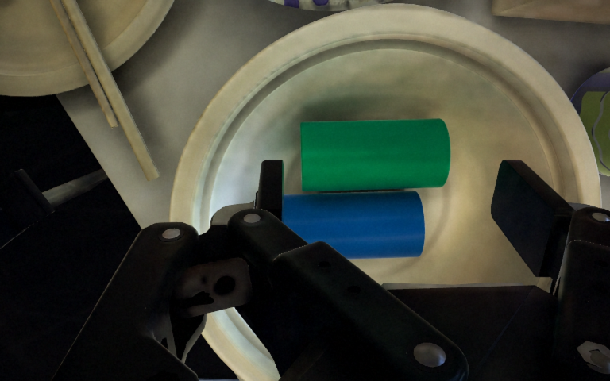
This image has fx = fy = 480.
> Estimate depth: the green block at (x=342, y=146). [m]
About 0.188 m from the camera.
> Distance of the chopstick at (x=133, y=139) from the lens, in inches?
Roughly 7.8 in.
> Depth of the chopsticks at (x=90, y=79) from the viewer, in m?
Roughly 0.193 m from the viewpoint.
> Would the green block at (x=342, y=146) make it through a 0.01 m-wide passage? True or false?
False
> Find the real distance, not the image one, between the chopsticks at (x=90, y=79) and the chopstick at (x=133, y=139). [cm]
It's about 2.8 cm.
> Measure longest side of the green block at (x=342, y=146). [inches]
I make the green block at (x=342, y=146) about 2.3 in.
